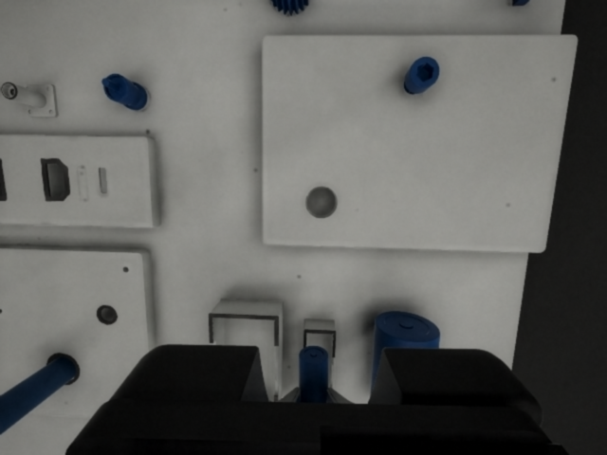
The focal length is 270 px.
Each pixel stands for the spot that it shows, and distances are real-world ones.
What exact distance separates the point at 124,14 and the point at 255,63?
0.076 metres

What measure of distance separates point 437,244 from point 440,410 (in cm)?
12.2

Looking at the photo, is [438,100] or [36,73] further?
[36,73]

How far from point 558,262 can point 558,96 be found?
0.096 meters

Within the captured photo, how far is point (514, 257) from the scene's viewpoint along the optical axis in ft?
0.513

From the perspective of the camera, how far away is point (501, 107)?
132 millimetres

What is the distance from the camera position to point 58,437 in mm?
188

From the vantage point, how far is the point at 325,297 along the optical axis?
16.5 centimetres

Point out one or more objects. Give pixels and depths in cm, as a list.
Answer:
- small blue connector (118,89): 13.8 cm
- small blue fastener (418,81): 11.9 cm
- blue cylinder (64,368): 16.4 cm

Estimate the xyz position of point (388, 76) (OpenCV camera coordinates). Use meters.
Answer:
(0.042, -0.075, 0.132)

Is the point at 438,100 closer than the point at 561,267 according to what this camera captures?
Yes

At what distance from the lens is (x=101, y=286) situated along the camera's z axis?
6.32 inches

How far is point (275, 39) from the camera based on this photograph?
13.2 cm

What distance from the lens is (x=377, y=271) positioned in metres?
0.161

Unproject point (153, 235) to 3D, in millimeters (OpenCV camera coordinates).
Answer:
(-92, 5, 164)

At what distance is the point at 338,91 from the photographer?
0.441 feet

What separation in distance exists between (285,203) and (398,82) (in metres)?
0.082

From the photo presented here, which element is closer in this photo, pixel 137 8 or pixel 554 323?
pixel 137 8
